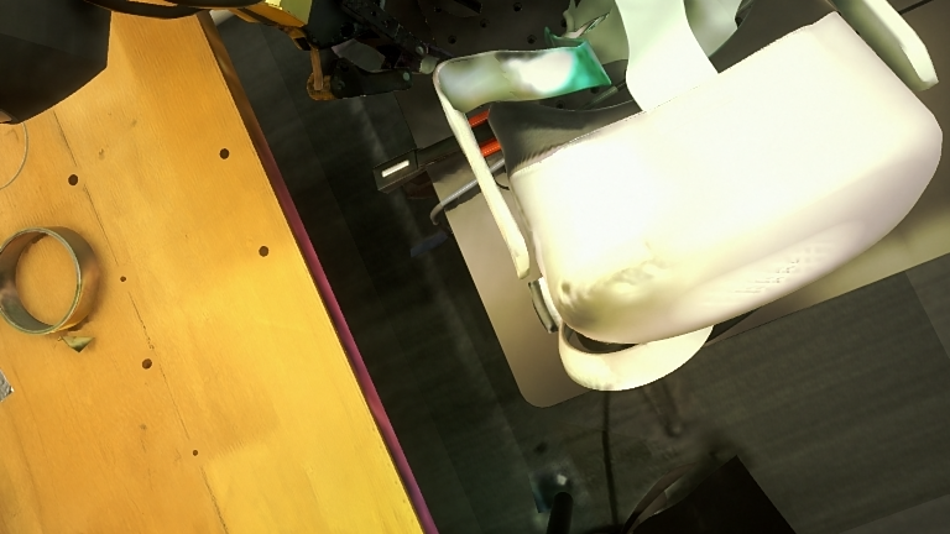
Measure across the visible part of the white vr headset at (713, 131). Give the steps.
Real span ≈ 18.0 cm
Edge pixels: (499, 228), (920, 38)
Apparent span = √((920 - 499)² + (228 - 38)²) = 462 px
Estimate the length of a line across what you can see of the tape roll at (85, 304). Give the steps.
Real span ≈ 8.1 cm
Edge pixels: (50, 226), (50, 332)
Apparent span = 332 - 226 = 106 px
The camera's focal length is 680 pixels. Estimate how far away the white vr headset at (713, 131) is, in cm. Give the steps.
Depth = focal length × real span / apparent span = 680 × 18.0 / 462 = 26.5 cm
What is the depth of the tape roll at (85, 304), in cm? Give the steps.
Depth = focal length × real span / apparent span = 680 × 8.1 / 106 = 52.0 cm
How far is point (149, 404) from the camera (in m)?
0.530
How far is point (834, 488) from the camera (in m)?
1.234
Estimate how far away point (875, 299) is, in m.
1.221
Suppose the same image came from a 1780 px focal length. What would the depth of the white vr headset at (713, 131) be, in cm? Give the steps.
Depth = focal length × real span / apparent span = 1780 × 18.0 / 462 = 69.4 cm
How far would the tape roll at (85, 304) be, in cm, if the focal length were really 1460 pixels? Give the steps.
Depth = focal length × real span / apparent span = 1460 × 8.1 / 106 = 111.6 cm
